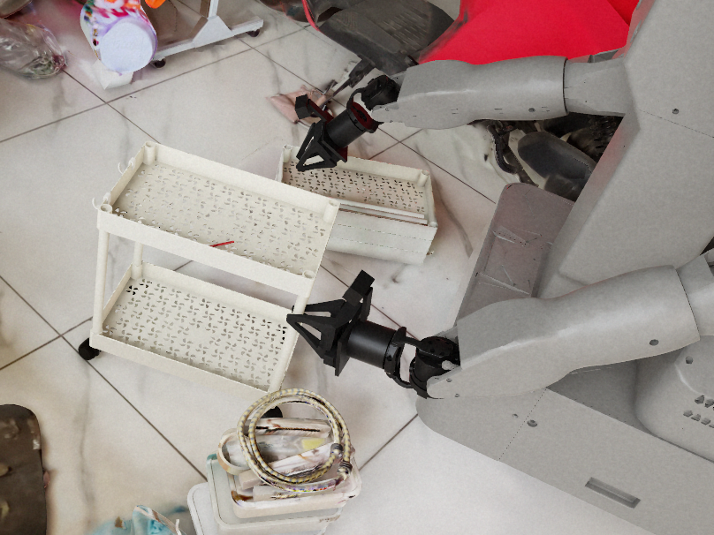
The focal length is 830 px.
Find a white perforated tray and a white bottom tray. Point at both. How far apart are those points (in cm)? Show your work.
White perforated tray: pixel (199, 251), depth ≈ 115.4 cm
White bottom tray: pixel (120, 346), depth ≈ 132.9 cm
Difference in the image plane ≈ 21.1 cm
Depth difference = 132.9 − 115.4 = 17.5 cm
Distance = √(difference in the image plane² + depth difference²) = √(21.1² + 17.5²) = 27.4 cm
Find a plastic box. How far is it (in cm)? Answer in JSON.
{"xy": [220, 493], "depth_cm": 112.2}
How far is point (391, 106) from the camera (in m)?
1.463
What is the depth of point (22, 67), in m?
1.939
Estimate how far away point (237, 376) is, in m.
1.357
